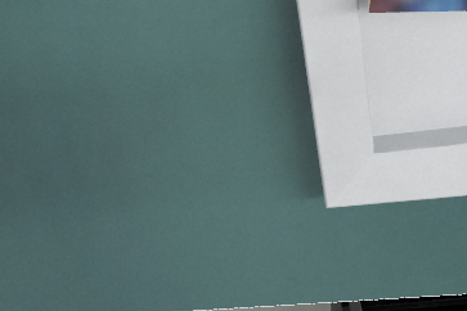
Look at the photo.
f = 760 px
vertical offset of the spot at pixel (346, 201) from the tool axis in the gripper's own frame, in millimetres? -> down: 37 mm
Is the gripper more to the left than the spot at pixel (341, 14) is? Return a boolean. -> true
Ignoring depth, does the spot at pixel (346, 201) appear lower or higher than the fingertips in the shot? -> higher
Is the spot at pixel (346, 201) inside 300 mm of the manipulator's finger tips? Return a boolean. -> true
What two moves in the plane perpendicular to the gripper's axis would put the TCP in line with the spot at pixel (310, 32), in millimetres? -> right: 39 mm, then up: 17 mm
